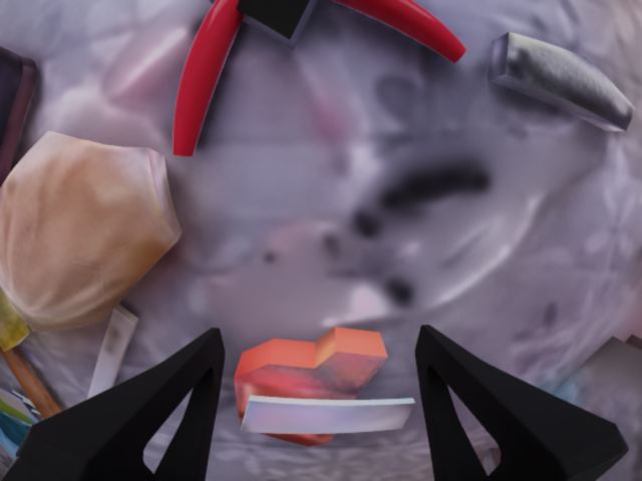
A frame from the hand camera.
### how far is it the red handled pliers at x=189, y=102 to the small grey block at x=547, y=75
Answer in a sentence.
The distance of the red handled pliers at x=189, y=102 from the small grey block at x=547, y=75 is about 4.7 inches.

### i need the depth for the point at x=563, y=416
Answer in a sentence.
The z-distance from the camera to the point at x=563, y=416 is 1.8 inches.

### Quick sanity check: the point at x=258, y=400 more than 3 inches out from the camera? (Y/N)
Y

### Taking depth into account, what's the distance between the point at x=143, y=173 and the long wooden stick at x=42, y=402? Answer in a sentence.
Taking depth into account, the point at x=143, y=173 and the long wooden stick at x=42, y=402 are 6.5 inches apart.

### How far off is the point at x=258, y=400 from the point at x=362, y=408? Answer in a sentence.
The Euclidean distance from the point at x=362, y=408 to the point at x=258, y=400 measures 1.5 inches.

